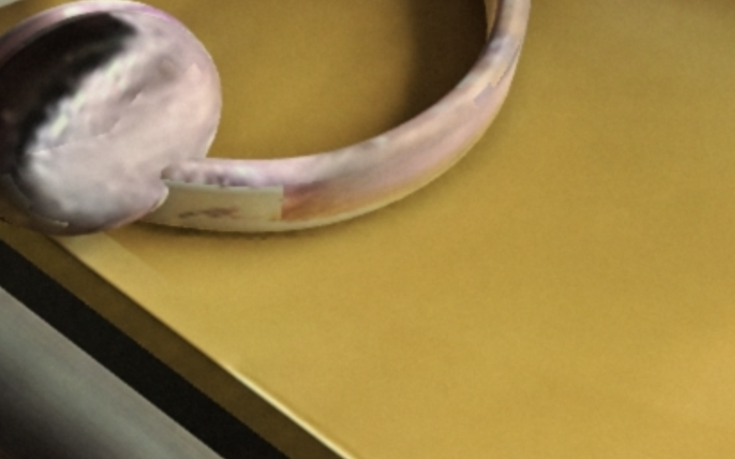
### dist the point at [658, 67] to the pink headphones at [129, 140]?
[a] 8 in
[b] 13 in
a

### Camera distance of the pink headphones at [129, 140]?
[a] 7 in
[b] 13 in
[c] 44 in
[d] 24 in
d

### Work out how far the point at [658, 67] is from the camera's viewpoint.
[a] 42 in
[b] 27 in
b

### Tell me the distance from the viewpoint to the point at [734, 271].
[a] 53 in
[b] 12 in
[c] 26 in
c

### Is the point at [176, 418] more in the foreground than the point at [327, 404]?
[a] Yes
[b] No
b

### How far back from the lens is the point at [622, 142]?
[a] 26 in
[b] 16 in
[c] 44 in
a

